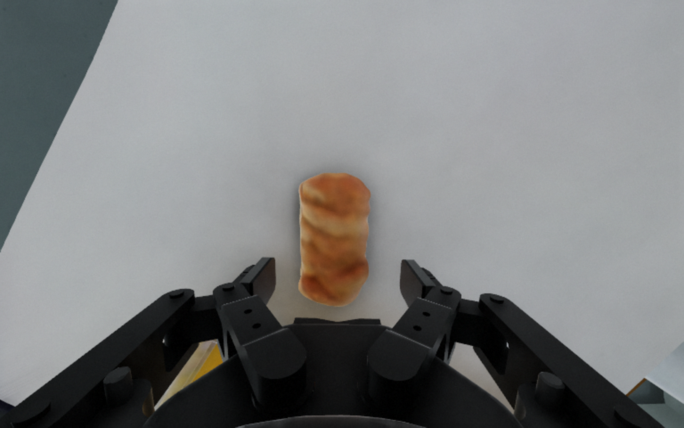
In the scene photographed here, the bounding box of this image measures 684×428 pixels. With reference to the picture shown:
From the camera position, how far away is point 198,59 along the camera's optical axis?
0.614ft

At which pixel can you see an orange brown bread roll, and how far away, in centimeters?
(344, 195), 17.3 centimeters

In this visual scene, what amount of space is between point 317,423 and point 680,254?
1.244ft

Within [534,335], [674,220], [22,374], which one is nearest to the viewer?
[534,335]

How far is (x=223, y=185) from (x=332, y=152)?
100 millimetres

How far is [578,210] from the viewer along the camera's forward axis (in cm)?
21.3

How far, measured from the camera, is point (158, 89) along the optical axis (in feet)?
0.626

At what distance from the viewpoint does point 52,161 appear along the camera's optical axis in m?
0.200

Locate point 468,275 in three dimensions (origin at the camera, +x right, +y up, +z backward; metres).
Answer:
(0.120, -0.058, -0.223)

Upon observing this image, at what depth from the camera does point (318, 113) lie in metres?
0.196

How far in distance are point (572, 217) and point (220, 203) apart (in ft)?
1.047

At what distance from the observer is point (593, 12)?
184 mm

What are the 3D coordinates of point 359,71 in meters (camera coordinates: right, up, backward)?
(0.014, 0.115, -0.190)

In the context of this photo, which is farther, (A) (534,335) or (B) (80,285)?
(B) (80,285)

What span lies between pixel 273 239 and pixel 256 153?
0.077 metres

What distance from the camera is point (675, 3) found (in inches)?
7.22

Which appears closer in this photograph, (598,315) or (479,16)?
(479,16)

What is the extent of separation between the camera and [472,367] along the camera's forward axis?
9.52 inches
